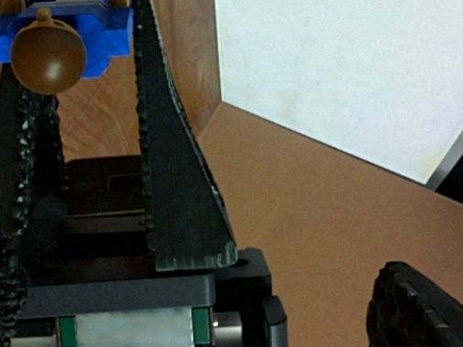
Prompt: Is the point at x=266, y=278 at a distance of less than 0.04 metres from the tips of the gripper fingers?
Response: nope

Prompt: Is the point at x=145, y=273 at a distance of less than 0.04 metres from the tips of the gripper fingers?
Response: nope

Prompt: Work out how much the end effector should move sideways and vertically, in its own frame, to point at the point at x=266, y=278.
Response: right: 0.020 metres, down: 0.051 metres

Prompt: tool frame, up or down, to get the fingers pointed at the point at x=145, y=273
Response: down

